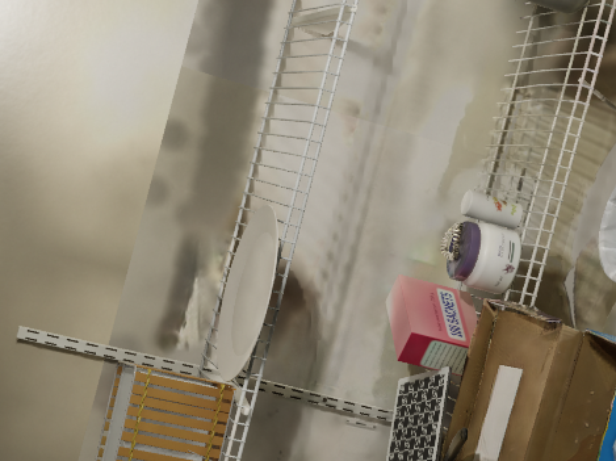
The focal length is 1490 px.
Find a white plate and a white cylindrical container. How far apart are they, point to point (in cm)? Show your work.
White plate: pixel (239, 322), depth ≈ 227.3 cm
White cylindrical container: pixel (494, 214), depth ≈ 237.4 cm
Difference in the image plane ≈ 43.0 cm
Depth difference = 237.4 - 227.3 = 10.1 cm
Straight-line distance = √(difference in the image plane² + depth difference²) = √(43.0² + 10.1²) = 44.2 cm
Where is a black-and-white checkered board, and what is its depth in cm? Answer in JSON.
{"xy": [419, 460], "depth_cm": 239.9}
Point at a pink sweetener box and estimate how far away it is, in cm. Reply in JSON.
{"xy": [434, 315], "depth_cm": 241.6}
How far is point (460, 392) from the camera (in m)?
2.327
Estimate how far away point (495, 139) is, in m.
2.632
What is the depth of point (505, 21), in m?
2.611
